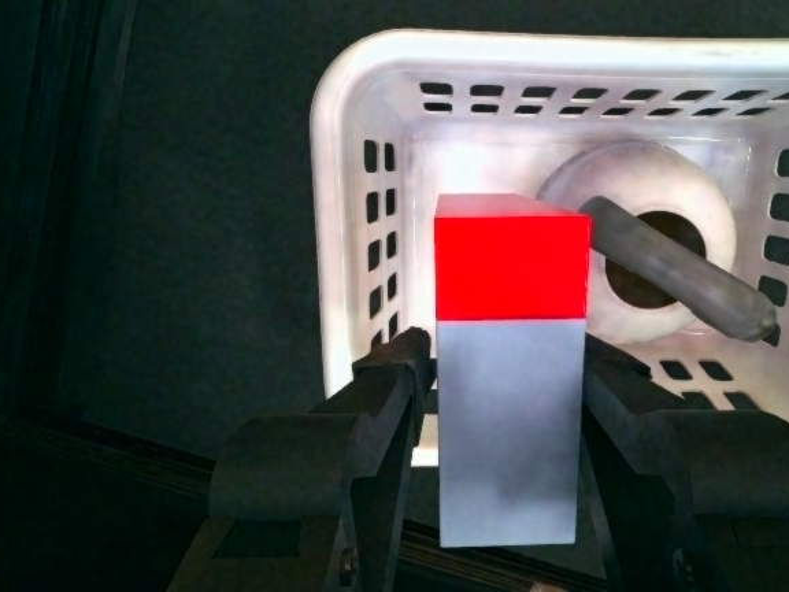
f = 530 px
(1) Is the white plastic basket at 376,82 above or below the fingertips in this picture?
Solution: Above.
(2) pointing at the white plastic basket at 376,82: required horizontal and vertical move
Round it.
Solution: Left by 5 centimetres, up by 7 centimetres.
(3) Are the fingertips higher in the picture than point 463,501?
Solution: Yes.
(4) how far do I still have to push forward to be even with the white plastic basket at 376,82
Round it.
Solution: 11 centimetres.
